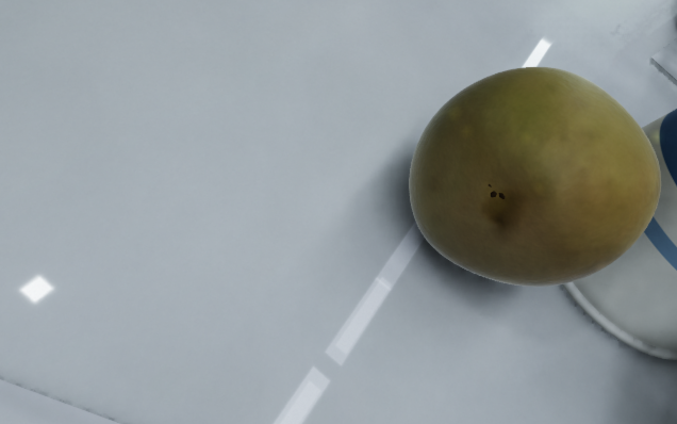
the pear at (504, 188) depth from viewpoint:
3.5 inches
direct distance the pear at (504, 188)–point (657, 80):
9.4 inches
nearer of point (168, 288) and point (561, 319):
point (168, 288)
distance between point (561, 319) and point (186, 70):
6.8 inches
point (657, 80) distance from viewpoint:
9.6 inches
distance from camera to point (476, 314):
5.0 inches
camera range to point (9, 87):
4.6 inches
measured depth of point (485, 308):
5.0 inches
